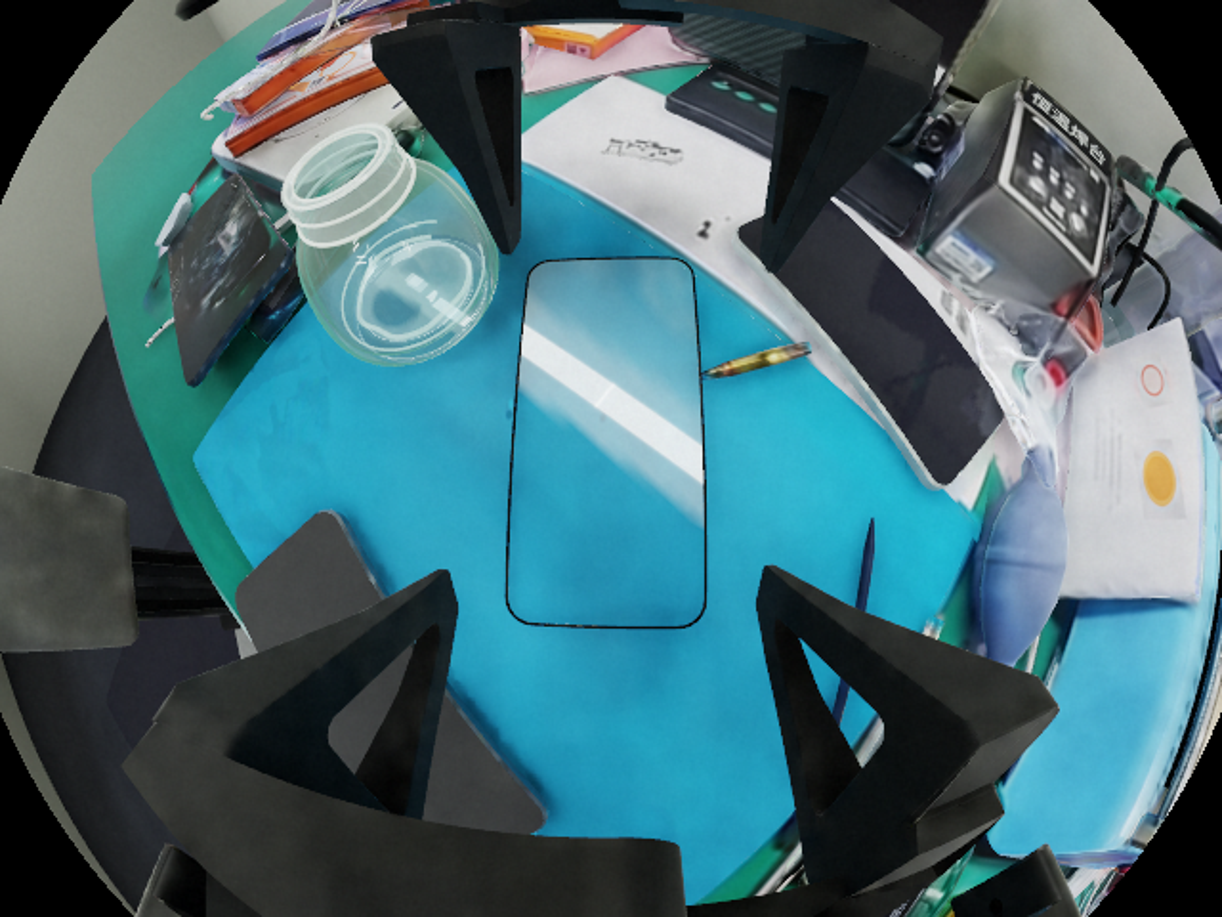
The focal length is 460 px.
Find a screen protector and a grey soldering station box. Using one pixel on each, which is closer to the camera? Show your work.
Screen protector: pixel (610, 562), depth ≈ 15.5 cm
Grey soldering station box: pixel (1024, 201), depth ≈ 12.0 cm
Comparison: 12.0 < 15.5
Closer to the camera: grey soldering station box
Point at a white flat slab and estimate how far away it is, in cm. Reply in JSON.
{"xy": [680, 209], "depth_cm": 19.5}
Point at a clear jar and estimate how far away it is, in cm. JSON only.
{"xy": [405, 266], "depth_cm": 12.6}
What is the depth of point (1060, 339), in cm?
15.6
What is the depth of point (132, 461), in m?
0.96
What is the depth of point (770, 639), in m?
0.10
